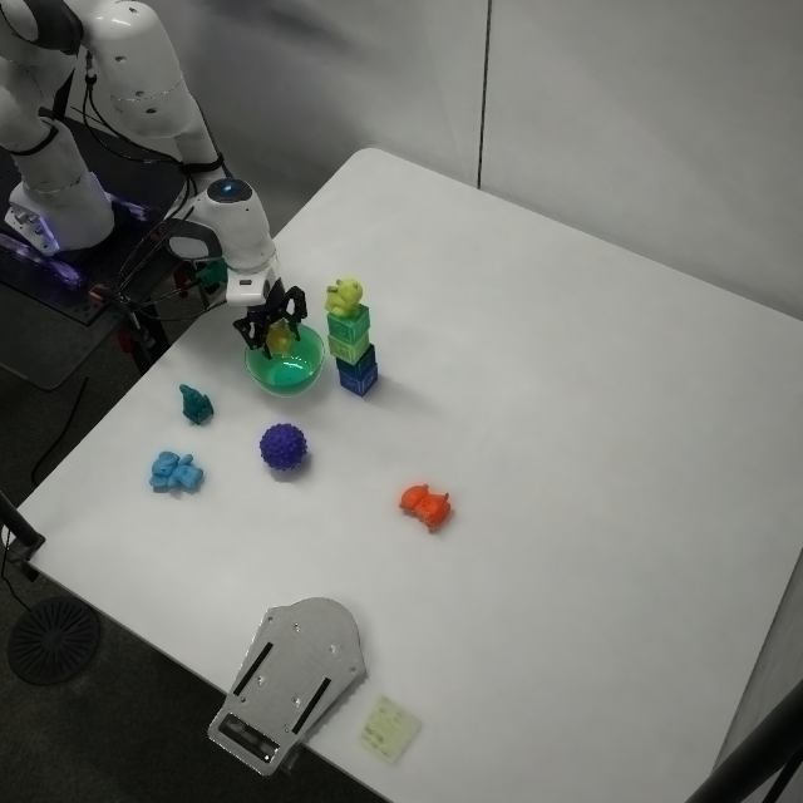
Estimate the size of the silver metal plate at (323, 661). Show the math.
Actual span ~ 27.9 cm
Opposite edges: (235, 757), (341, 604)
Apparent span = sqrt((341 - 235)**2 + (757 - 604)**2) = 186 px
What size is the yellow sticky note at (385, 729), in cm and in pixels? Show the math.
Actual span ~ 7.7 cm
Opposite edges: (371, 750), (401, 707)
Apparent span = sqrt((401 - 371)**2 + (750 - 707)**2) = 52 px
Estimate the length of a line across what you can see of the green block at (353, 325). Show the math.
Actual span ~ 7.4 cm
Opposite edges: (330, 332), (370, 321)
Apparent span = sqrt((370 - 330)**2 + (332 - 321)**2) = 41 px
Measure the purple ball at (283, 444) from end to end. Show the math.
Actual span ~ 8.5 cm
Opposite edges: (283, 424), (283, 471)
Apparent span = 471 - 424 = 47 px
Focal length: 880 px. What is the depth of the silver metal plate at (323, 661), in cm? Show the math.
Distance = focal length * actual span / apparent span = 880 * 27.9 / 186 = 132.0 cm
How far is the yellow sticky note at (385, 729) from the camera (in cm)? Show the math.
Distance = focal length * actual span / apparent span = 880 * 7.7 / 52 = 130.3 cm
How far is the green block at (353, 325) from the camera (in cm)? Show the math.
Distance = focal length * actual span / apparent span = 880 * 7.4 / 41 = 158.8 cm
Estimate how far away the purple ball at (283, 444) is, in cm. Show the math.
Distance = focal length * actual span / apparent span = 880 * 8.5 / 47 = 159.1 cm
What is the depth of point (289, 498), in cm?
158.6
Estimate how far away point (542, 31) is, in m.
1.63
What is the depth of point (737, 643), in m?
1.42
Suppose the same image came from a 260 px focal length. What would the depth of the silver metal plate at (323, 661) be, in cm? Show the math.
Distance = focal length * actual span / apparent span = 260 * 27.9 / 186 = 39.0 cm
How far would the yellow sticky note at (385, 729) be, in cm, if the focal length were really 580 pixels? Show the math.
Distance = focal length * actual span / apparent span = 580 * 7.7 / 52 = 85.9 cm
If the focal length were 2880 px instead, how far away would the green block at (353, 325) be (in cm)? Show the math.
Distance = focal length * actual span / apparent span = 2880 * 7.4 / 41 = 519.8 cm
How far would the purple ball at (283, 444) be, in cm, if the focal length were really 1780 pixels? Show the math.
Distance = focal length * actual span / apparent span = 1780 * 8.5 / 47 = 321.9 cm
